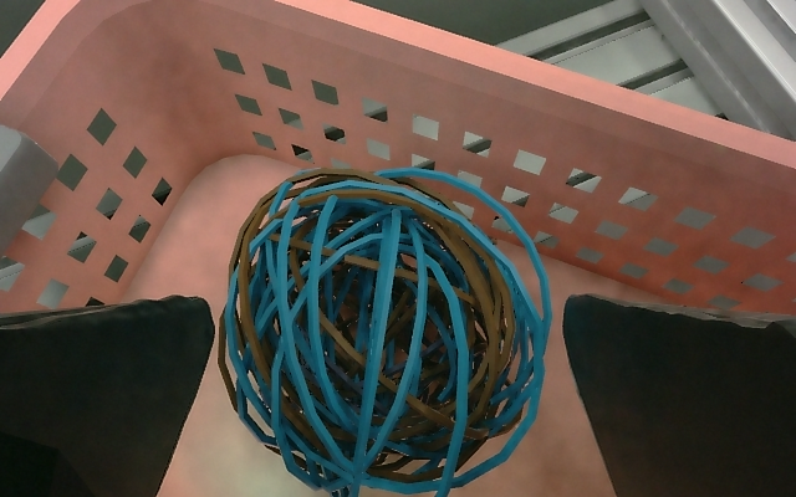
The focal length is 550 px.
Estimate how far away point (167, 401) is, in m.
0.104
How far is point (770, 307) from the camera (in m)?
0.176
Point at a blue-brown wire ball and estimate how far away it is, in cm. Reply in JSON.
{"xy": [292, 364], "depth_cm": 11.6}
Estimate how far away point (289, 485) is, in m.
0.173
